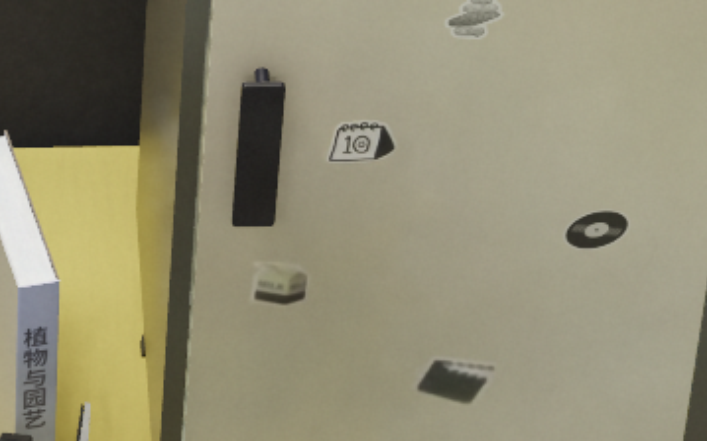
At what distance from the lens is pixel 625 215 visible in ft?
13.729

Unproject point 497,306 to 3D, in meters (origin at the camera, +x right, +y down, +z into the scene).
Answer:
(0.103, 0.062, 4.243)

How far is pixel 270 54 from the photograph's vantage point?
404.3 cm

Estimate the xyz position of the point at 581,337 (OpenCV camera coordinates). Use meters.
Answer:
(0.165, 0.085, 4.274)

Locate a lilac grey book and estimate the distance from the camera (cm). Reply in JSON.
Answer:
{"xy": [10, 386], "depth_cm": 444.7}

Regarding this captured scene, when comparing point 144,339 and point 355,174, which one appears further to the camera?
point 144,339

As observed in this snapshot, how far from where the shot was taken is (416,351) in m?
4.272

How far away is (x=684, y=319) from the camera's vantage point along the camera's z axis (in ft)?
14.002

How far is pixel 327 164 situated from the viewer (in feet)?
13.534

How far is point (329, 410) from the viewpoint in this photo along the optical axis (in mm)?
4311

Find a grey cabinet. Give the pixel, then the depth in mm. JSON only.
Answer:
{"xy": [440, 256], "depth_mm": 4202}

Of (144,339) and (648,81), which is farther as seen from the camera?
(144,339)

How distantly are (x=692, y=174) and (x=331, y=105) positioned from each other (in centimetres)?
26.9

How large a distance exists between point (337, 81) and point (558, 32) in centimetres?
15.6

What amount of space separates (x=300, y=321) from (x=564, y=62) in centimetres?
31.0

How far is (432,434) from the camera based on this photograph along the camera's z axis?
4338 mm

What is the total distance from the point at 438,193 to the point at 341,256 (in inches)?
3.56

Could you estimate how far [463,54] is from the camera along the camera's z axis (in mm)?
4057
